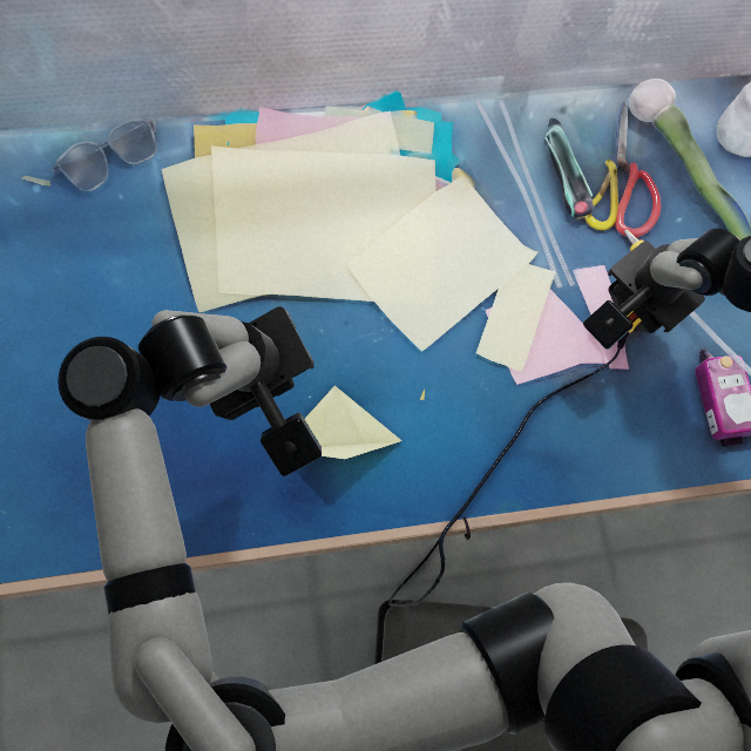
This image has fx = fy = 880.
the pale yellow paper sheet at (508, 327) aperture needed (cm): 6.1
estimated 3D distance, the black power cord at (445, 530) to the yellow folded paper triangle at (356, 435) (cm): 15.4
straight-line distance the pink paper sheet at (565, 336) to the purple power strip at (732, 412) (cm): 22.2
